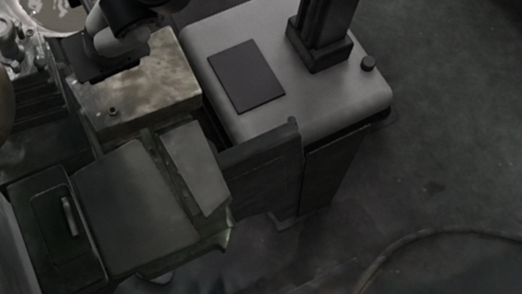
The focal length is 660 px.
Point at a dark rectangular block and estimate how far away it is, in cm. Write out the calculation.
Pixel: (111, 202)
Opposite edges: (110, 152), (157, 262)
Size in pixels = sqrt((157 - 110)**2 + (262 - 152)**2) = 120 px
Physical size ~ 17.5 cm
Depth = focal length * physical size / size in pixels = 660 * 17.5 / 120 = 96.2 cm
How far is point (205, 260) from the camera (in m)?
1.78
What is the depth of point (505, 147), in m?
1.96
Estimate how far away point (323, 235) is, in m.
1.82
